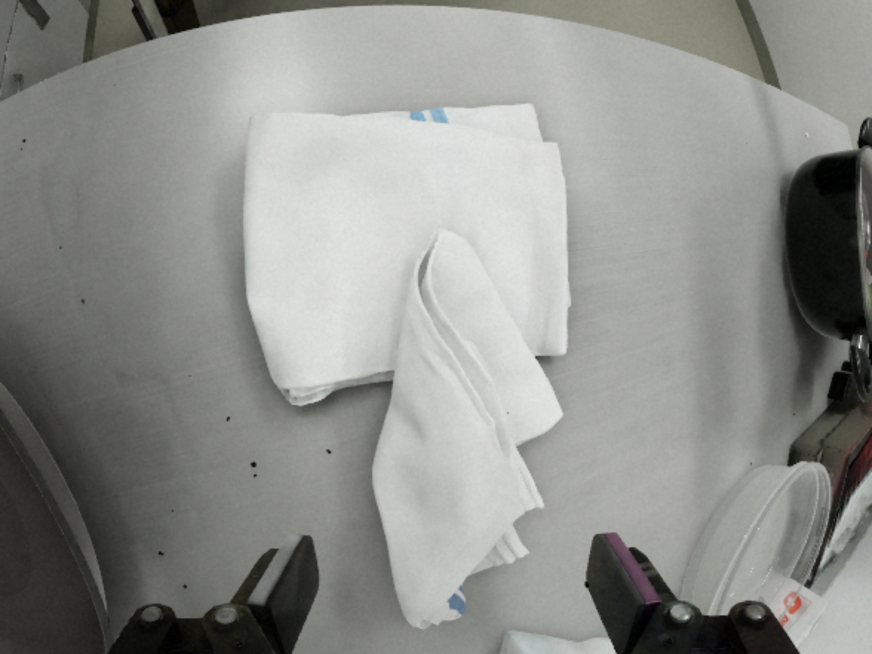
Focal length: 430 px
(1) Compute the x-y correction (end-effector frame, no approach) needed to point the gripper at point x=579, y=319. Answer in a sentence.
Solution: Lining the jaws up with point x=579, y=319 requires a translation of 90 mm to the right and 61 mm up.
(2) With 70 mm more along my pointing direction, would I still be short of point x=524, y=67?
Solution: Yes.
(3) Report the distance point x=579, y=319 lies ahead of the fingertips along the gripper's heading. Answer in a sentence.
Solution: The remaining forward travel before the fingers are even with point x=579, y=319 is 166 mm.
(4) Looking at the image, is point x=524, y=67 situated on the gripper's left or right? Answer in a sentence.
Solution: Aligning the TCP with point x=524, y=67 requires a shift to the right.
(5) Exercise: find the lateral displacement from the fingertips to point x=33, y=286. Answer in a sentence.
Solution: The arm's lateral step to align the jaws with point x=33, y=286 is 246 mm to the left.
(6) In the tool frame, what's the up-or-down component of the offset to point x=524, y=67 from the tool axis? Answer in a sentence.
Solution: Measured in the wrist cam image, point x=524, y=67's vertical distance from the end effector's aim line is 242 mm up.
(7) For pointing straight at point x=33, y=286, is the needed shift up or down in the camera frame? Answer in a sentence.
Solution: To face point x=33, y=286 head-on, the arm should shift in its camera frame up.
